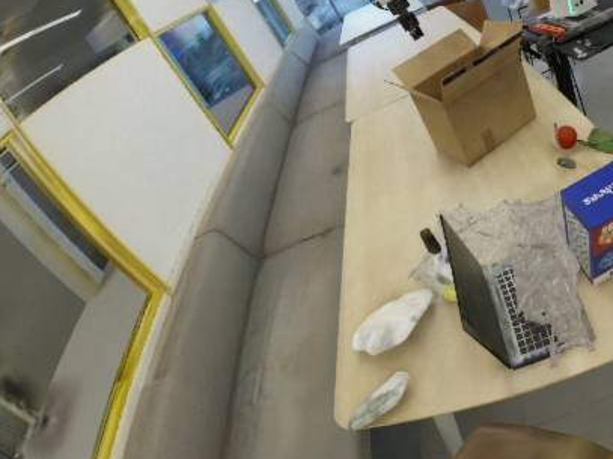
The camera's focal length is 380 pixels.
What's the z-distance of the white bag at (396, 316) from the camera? The camera is 85.1 cm from the white bag at (396, 316).
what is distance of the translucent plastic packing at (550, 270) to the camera About 72.1 cm.
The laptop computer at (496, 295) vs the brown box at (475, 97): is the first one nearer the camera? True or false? True
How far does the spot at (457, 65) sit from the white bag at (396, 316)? Roughly 89.1 cm.
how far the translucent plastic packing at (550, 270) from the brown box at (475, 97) They're about 58.4 cm apart.
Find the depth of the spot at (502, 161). The spot at (502, 161) sits about 107.7 cm away.
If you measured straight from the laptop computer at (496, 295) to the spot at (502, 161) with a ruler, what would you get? roughly 50.4 cm
